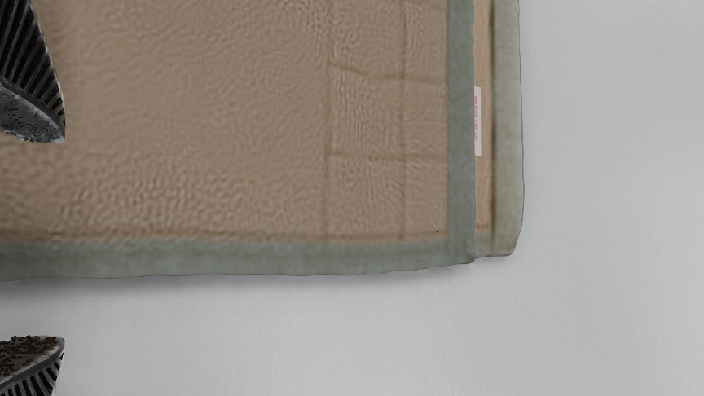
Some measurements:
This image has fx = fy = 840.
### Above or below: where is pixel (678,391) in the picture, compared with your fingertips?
below

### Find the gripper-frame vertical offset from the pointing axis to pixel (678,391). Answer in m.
0.079 m down

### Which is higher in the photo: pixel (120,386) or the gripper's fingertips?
the gripper's fingertips

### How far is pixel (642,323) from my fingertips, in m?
0.311 m

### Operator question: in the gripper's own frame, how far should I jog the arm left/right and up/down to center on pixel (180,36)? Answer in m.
0.013 m right, then 0.061 m up

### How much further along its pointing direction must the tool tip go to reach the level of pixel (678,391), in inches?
10.5 in

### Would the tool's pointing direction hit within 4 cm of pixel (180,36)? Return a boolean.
false

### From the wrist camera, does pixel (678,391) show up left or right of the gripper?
right

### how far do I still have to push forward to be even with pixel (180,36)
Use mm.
54 mm

